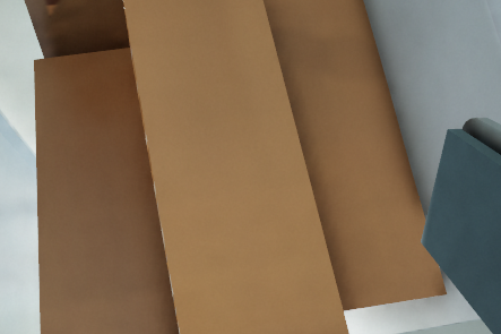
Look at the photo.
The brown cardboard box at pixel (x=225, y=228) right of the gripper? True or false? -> True
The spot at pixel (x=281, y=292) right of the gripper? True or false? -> True
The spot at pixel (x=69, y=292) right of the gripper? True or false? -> False
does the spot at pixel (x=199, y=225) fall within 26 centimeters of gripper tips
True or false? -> True
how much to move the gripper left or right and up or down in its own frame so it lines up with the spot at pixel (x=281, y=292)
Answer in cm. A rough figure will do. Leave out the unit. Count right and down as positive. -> [3, 8]
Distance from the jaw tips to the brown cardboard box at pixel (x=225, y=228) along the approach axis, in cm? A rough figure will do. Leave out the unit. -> 9
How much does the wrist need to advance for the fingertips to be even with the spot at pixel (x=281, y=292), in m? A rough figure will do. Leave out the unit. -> 0.08
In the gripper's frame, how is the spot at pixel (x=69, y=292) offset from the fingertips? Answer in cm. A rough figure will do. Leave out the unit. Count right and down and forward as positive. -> [-6, 10, 10]
